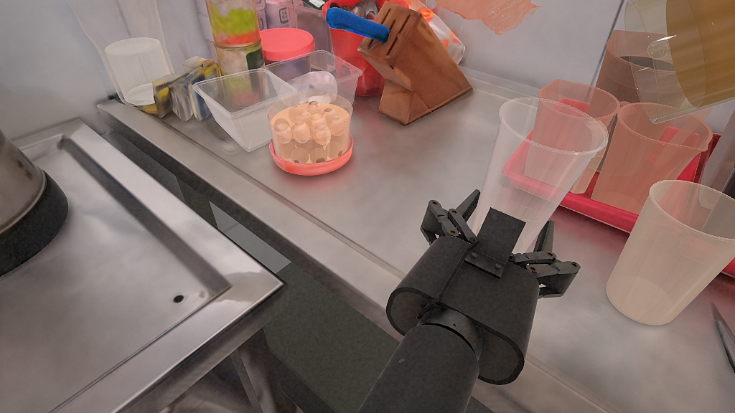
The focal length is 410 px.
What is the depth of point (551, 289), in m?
0.342
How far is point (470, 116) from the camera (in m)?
0.751
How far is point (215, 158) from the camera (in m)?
0.633
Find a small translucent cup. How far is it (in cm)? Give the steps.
Location: (691, 215)
Edge pixels: (646, 324), (708, 187)
Span in the image = √((708 − 646)² + (324 − 187)²) = 150 px
True span ≈ 14.5 cm
Depth = focal length × true span ÷ span in the image = 410 × 14.5 ÷ 150 = 39.6 cm
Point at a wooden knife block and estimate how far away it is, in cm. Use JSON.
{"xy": [431, 71], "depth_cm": 69.6}
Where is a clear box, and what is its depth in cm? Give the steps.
Location: (253, 90)
Edge pixels: (219, 125), (272, 73)
Span in the image = √((272 − 219)² + (125 − 73)²) = 74 px
True span ≈ 13.1 cm
Depth = focal length × true span ÷ span in the image = 410 × 13.1 ÷ 74 = 72.6 cm
